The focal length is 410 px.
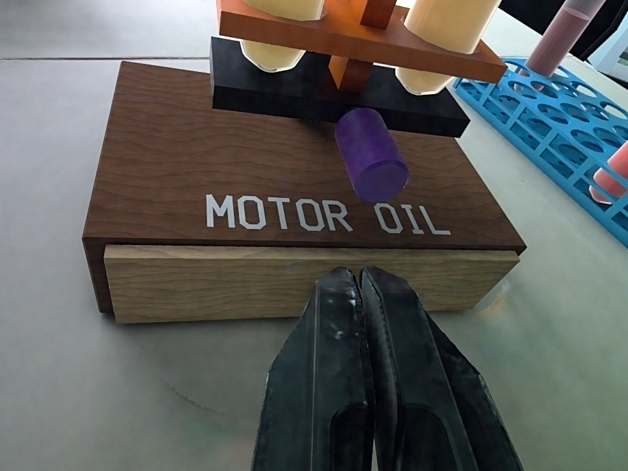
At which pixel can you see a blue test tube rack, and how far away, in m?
[562,156], 0.318 m

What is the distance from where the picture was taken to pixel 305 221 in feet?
0.518

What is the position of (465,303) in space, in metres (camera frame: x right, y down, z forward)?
(0.075, 0.034, 0.202)

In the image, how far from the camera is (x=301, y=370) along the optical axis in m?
0.064

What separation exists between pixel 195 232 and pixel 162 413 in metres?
0.065

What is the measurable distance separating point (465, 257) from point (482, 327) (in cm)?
5.6

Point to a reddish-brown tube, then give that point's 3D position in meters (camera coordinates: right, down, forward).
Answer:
[553, 53], at (0.223, -0.170, 0.377)

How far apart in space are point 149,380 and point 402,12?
16.9cm

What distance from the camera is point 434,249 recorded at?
0.169m

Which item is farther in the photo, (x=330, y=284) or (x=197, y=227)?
(x=197, y=227)

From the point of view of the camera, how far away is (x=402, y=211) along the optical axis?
0.178m

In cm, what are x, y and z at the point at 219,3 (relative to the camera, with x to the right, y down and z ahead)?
(-2.8, -6.8, 11.9)

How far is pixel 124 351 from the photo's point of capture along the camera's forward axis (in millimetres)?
154

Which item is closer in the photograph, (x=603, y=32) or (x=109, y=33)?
(x=109, y=33)

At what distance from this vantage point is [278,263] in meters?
0.147

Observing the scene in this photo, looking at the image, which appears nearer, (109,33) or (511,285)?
(511,285)

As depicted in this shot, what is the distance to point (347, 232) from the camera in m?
0.160

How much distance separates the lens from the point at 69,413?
0.445 feet

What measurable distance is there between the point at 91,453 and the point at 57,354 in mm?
38
